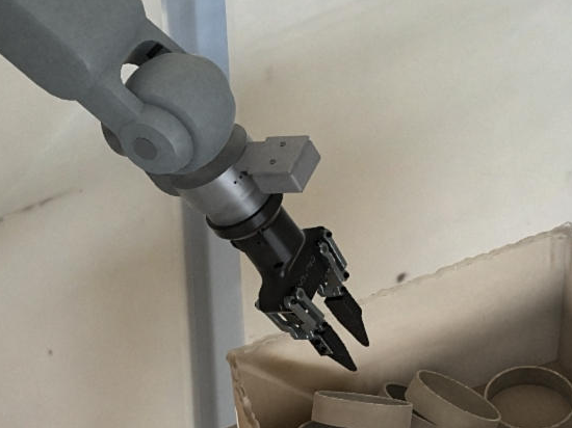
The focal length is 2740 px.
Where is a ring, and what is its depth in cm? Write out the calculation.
Location: (362, 407)
Edges: (313, 406), (410, 418)
Size in the image = √((410 - 313)² + (418 - 406)²) = 98 px
Physical size ≈ 8.9 cm
Depth = focal length × physical size / size in the image = 2740 × 8.9 / 98 = 248.8 cm
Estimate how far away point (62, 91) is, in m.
2.186
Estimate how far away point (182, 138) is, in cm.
217.5
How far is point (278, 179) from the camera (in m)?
2.192
